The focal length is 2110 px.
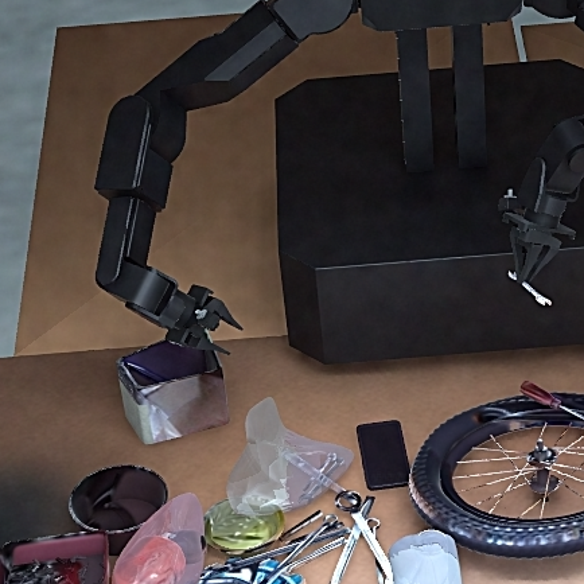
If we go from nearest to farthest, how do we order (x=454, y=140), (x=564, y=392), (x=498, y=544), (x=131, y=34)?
(x=498, y=544) → (x=564, y=392) → (x=454, y=140) → (x=131, y=34)

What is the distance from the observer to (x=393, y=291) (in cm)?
357.3

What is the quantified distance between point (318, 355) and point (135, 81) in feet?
3.661

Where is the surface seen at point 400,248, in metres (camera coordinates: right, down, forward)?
(0.183, -0.074, 3.567)

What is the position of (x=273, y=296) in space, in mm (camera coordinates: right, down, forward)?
(-34, 9, 3910)

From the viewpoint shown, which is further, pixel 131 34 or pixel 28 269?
pixel 131 34

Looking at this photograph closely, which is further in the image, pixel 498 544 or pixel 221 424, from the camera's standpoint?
pixel 221 424

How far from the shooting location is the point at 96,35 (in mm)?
4721

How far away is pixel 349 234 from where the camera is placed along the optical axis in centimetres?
361.1

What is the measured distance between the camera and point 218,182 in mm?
4223

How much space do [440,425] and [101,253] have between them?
0.631 metres

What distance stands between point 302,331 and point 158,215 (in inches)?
23.51

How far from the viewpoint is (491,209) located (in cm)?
363.4

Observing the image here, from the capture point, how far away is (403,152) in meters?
3.796

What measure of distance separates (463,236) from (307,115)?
19.33 inches

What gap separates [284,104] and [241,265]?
314mm

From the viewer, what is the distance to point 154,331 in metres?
3.857

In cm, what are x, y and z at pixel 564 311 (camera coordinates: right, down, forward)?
(46.8, 3.3, 360.6)

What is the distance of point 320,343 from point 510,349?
33.1cm

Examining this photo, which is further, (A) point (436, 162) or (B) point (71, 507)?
(A) point (436, 162)

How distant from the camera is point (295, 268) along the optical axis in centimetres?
358.3

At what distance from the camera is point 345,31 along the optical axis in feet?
15.249

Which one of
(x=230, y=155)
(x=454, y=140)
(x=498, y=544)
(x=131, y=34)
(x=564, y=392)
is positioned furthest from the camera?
(x=131, y=34)
